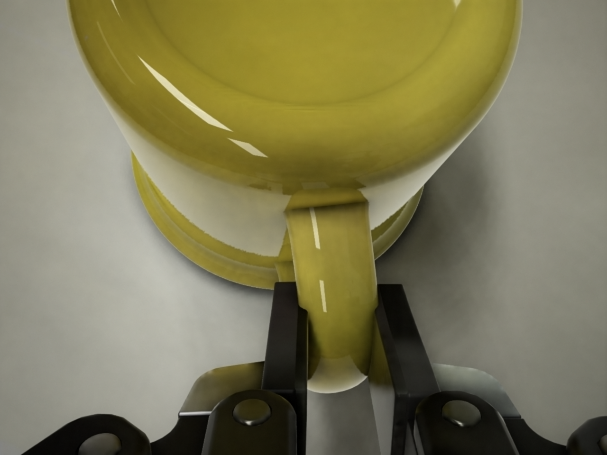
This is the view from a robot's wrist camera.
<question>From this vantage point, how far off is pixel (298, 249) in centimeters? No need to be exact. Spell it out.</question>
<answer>ten centimetres</answer>
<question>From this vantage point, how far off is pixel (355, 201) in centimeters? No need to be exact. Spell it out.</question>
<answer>ten centimetres</answer>
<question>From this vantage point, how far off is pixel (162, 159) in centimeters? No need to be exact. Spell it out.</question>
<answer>ten centimetres</answer>
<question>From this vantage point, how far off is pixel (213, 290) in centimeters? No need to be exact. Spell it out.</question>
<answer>eighteen centimetres</answer>
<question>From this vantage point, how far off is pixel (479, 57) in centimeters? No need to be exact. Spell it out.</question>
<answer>ten centimetres</answer>
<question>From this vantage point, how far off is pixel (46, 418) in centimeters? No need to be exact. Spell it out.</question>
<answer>seventeen centimetres</answer>
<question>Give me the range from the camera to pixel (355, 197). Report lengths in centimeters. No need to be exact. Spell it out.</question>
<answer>ten centimetres</answer>
